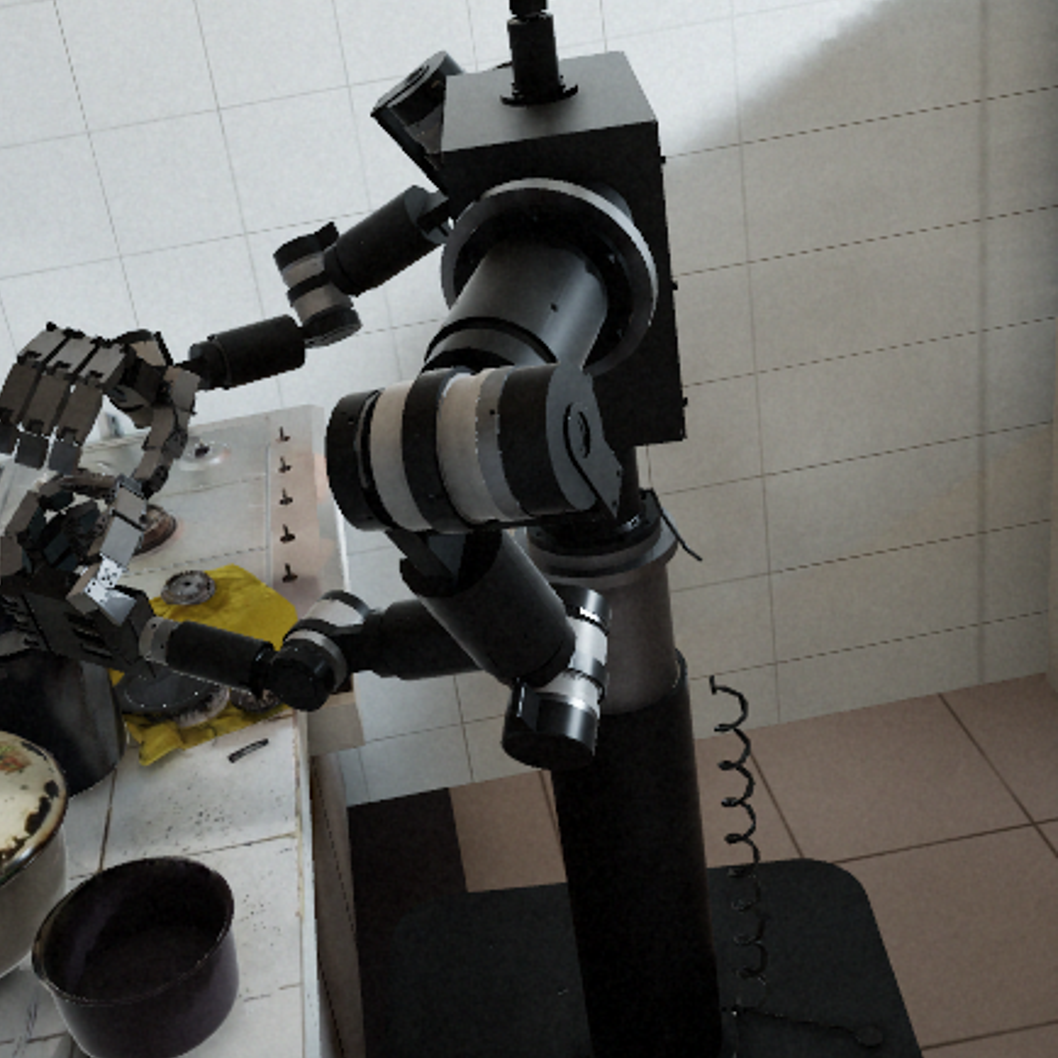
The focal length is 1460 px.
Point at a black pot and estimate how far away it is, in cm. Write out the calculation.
Position in the image: (103, 944)
Endpoints: (32, 958), (238, 958)
Apparent span = 238 - 32 = 206 px
Physical span ≈ 17.3 cm
Depth = focal length * physical span / apparent span = 1460 * 17.3 / 206 = 122.6 cm
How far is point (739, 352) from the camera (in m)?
2.52
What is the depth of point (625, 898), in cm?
155.2
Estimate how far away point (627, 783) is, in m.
1.49
